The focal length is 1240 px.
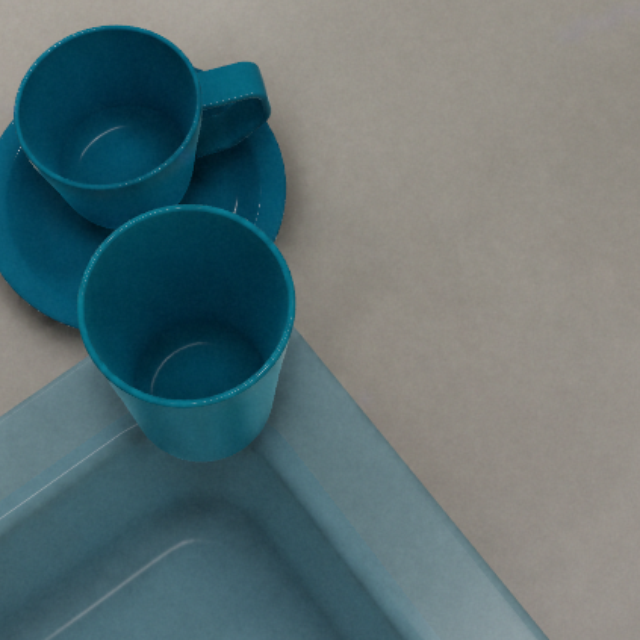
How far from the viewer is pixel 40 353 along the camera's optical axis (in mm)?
379

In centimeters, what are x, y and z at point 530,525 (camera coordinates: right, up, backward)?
(5.7, -5.7, -36.2)

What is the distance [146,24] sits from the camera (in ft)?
1.387

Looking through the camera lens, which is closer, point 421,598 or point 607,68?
point 421,598

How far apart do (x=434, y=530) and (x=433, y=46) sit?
199 millimetres

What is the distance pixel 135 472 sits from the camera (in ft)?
0.967

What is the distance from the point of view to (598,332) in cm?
38.3

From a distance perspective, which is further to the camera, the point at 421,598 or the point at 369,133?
the point at 369,133

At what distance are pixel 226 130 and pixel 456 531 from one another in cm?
16.2

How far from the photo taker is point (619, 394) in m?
0.377

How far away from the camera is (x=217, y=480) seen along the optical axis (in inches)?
12.14

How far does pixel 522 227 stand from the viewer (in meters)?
0.395

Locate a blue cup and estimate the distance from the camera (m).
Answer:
(74,112), 0.387 m

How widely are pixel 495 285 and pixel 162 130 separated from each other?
0.115 metres

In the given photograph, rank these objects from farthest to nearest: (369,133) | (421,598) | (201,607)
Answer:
(369,133) > (201,607) > (421,598)

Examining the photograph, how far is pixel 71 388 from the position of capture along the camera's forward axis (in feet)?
0.936

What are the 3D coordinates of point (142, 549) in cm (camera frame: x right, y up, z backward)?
(-4.6, -5.9, -32.0)

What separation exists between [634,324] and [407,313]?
0.215 ft
